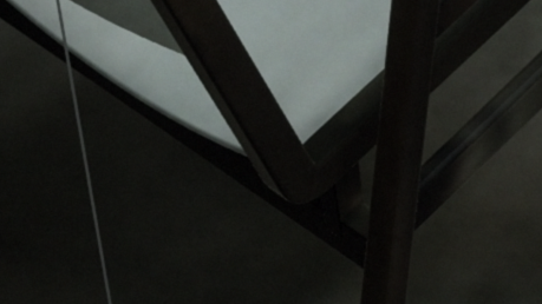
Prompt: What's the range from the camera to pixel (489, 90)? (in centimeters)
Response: 293 centimeters

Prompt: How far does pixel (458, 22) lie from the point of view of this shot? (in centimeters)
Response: 241 centimeters

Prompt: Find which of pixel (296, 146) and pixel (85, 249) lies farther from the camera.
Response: pixel (85, 249)

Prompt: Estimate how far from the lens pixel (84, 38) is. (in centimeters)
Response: 254 centimeters

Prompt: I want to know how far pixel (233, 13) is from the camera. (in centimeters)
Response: 252 centimeters

